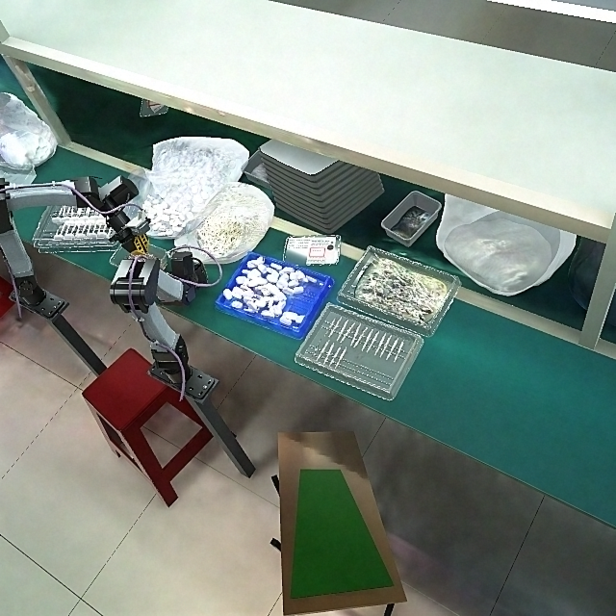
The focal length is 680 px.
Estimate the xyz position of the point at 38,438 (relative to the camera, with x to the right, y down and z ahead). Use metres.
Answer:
(-1.103, 0.535, 2.786)

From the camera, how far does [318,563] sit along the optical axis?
6.117ft

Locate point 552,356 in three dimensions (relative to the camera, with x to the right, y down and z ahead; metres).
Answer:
(0.635, 0.126, 1.762)

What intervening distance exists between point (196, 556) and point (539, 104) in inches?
72.08

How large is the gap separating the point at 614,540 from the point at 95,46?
227.4 centimetres

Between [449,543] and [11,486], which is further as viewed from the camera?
[11,486]

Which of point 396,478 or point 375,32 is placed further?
point 396,478

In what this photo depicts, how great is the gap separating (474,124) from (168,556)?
70.08 inches

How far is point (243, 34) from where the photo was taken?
6.627ft

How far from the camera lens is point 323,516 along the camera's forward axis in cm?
193.4

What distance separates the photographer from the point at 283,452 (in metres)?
2.071

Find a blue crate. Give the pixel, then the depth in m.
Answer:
(309, 305), 1.989 m

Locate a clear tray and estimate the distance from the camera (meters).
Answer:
(367, 373), 1.829 meters

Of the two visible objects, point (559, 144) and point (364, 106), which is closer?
point (559, 144)

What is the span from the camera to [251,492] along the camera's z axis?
249.3cm

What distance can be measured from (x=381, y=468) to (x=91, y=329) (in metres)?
1.458

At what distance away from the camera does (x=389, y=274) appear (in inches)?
77.85

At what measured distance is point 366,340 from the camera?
188.1cm

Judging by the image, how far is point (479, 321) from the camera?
1858mm
